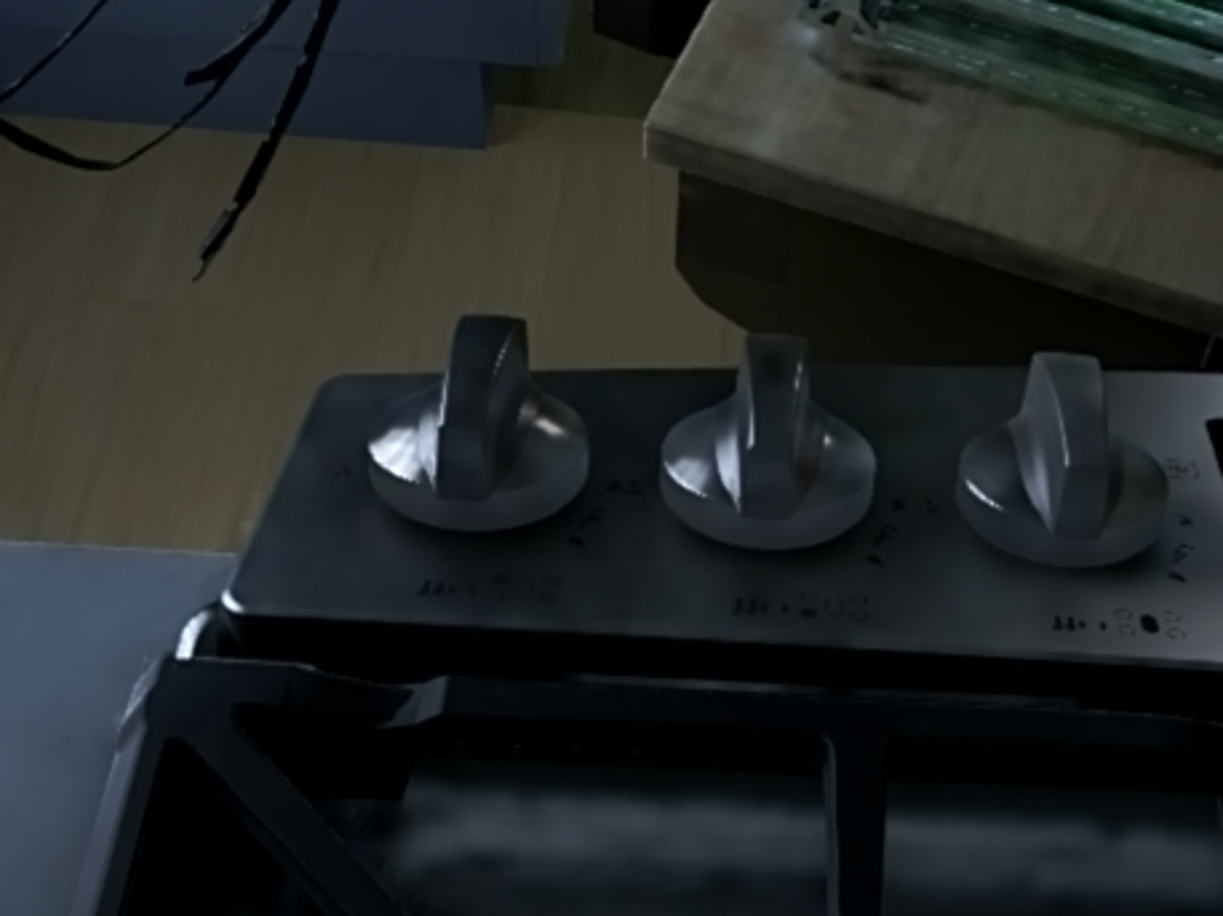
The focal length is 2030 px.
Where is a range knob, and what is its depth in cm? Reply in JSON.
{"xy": [476, 458], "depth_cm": 44.9}
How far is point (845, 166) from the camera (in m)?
0.795
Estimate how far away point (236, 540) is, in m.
1.553
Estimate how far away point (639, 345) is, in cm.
172.0
